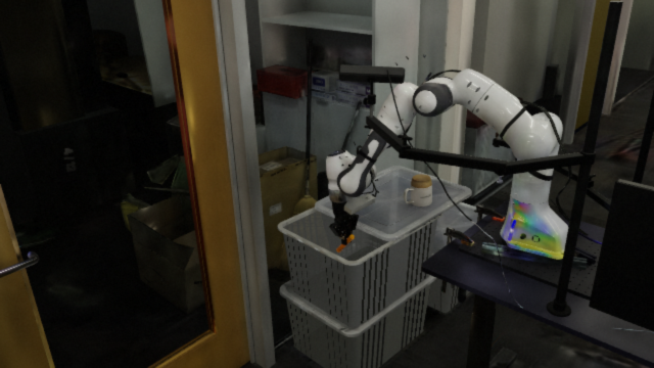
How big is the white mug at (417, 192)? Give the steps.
Real span ≈ 13.1 cm
Edge pixels: (417, 175), (417, 206)
Span in the image = 206 − 175 = 31 px
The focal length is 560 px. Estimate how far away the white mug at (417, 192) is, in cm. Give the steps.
Distance = focal length × real span / span in the image = 560 × 13.1 / 31 = 236.6 cm
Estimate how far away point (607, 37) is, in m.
1.190
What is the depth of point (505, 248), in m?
1.721
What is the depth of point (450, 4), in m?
2.800
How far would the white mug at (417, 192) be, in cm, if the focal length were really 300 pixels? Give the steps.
Distance = focal length × real span / span in the image = 300 × 13.1 / 31 = 126.8 cm
